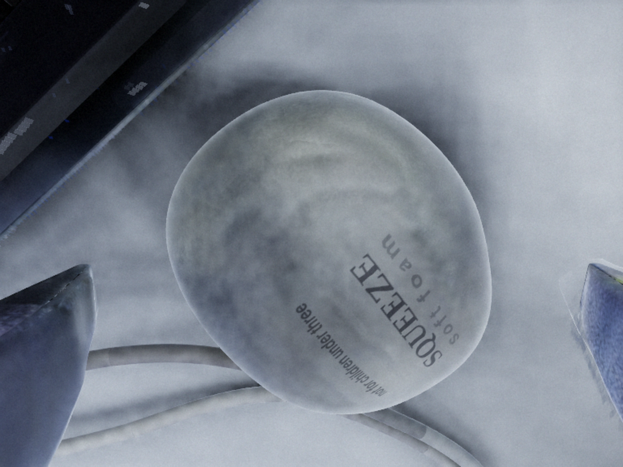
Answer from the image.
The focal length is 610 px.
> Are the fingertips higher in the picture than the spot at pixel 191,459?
yes
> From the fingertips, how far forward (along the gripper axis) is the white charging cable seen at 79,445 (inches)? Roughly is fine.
1
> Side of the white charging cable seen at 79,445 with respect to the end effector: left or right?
left
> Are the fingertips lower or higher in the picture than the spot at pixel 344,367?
higher
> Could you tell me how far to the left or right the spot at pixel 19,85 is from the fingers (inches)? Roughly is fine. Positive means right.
-2
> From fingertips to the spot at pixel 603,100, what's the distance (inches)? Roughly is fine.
3
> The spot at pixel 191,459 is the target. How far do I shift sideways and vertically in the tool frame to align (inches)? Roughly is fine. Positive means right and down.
[-2, 3]
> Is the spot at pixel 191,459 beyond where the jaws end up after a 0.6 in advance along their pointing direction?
yes
